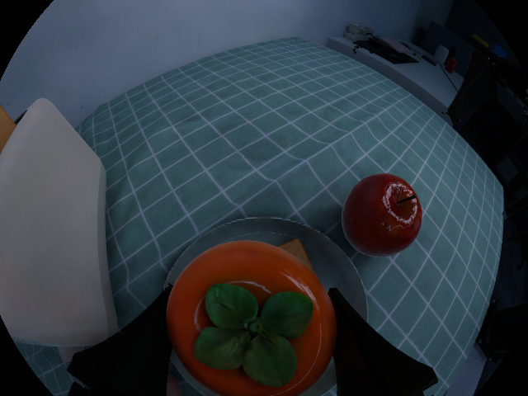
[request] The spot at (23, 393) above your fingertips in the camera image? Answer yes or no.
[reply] no
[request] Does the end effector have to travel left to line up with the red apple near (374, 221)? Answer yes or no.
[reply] no
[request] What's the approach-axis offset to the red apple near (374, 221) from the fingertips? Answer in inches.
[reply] 1.9
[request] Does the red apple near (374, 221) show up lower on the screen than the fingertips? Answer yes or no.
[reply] no
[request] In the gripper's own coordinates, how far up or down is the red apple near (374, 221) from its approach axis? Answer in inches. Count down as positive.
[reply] -0.9
